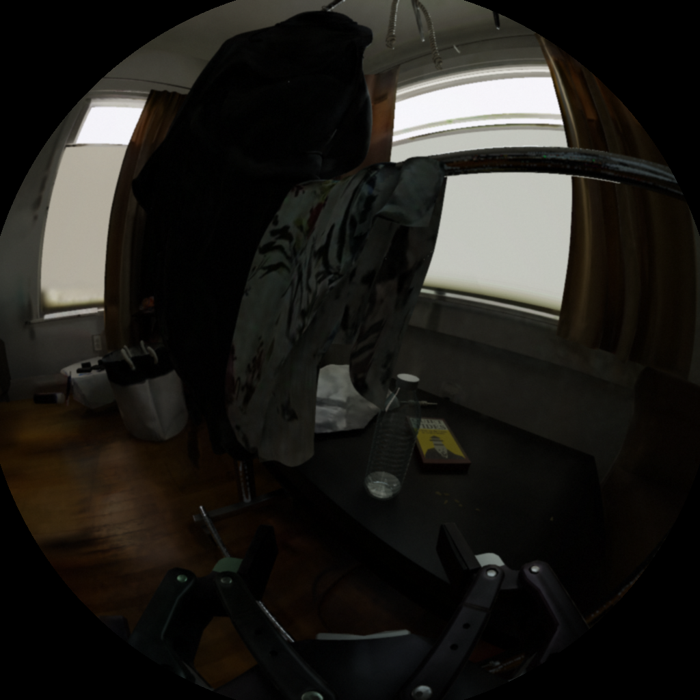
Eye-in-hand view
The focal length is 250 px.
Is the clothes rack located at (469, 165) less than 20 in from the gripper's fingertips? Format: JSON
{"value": true}

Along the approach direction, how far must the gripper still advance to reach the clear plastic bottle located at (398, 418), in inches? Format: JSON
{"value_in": 7.5}

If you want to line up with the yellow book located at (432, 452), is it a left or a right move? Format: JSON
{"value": "right"}

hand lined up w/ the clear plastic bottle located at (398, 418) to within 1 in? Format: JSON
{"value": false}

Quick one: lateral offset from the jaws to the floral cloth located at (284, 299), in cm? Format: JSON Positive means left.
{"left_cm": 6.9}

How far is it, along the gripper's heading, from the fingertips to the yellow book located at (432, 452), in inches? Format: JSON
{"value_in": 13.2}

